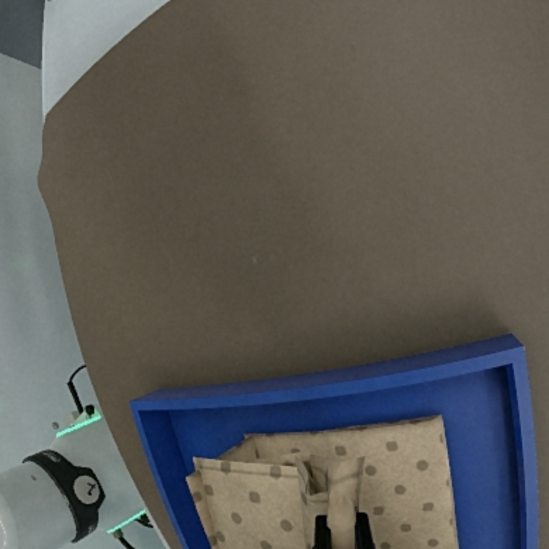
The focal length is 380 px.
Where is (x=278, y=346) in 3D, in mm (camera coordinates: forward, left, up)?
(275, -2, -52)

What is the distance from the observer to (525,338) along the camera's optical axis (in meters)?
0.20

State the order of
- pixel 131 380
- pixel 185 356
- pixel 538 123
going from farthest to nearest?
1. pixel 131 380
2. pixel 185 356
3. pixel 538 123

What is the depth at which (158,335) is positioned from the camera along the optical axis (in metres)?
0.32

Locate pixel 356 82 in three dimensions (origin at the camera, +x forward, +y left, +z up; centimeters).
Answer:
(24.4, -5.6, 13.7)

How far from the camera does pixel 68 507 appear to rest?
0.34 meters

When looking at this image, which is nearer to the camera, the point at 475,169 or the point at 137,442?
the point at 475,169

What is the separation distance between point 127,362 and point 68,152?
0.778 ft

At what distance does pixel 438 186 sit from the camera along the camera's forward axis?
22.4cm

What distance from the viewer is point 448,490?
0.21m

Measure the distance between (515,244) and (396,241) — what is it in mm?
78

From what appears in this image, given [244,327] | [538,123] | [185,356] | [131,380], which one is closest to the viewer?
[538,123]

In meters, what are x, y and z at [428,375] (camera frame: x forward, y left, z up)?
(0.193, -0.083, -0.056)

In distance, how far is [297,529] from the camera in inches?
7.32

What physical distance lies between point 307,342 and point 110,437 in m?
0.35

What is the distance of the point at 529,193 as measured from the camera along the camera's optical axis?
19.9 cm

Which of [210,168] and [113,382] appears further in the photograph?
[113,382]

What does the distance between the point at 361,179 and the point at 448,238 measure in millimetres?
70

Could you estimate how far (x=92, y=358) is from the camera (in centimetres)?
36.6

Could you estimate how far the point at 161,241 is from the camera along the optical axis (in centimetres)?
31.8

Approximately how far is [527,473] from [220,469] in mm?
185

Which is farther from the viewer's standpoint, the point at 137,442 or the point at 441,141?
the point at 137,442

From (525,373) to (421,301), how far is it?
0.269ft
